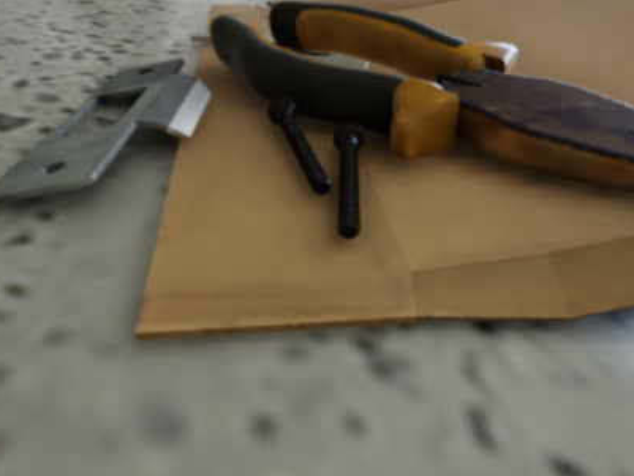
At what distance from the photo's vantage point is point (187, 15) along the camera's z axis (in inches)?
8.95

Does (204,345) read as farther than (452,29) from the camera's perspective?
No

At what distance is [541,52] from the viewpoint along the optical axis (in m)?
0.15

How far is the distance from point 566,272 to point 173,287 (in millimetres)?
63

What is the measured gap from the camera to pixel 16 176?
90 millimetres

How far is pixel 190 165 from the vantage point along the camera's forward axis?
0.10 m

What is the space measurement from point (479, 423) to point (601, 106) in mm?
76

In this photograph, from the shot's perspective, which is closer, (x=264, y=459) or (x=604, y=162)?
(x=264, y=459)

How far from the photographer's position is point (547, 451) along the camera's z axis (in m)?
0.05

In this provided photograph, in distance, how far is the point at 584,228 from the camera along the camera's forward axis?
79 mm

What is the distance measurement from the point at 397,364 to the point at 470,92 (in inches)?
2.76

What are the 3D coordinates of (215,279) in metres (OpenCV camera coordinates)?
(-0.015, 0.006, 0.072)

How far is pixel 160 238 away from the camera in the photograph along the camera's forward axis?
0.08 metres

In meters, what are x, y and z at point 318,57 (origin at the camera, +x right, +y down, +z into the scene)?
(0.001, -0.061, 0.158)

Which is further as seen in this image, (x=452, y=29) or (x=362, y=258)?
(x=452, y=29)

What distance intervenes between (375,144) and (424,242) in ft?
0.13

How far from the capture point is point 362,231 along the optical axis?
0.08 m

